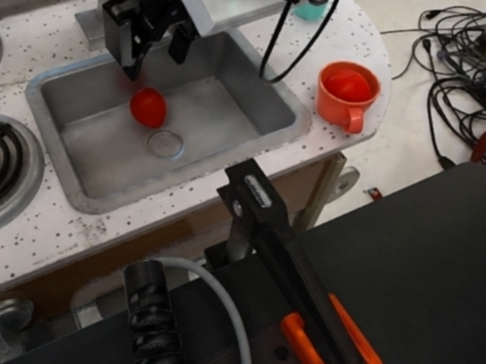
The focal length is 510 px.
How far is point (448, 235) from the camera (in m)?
0.274
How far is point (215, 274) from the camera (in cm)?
25.7
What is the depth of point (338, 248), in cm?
26.8
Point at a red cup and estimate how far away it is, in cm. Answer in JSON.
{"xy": [336, 110], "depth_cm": 48.5}
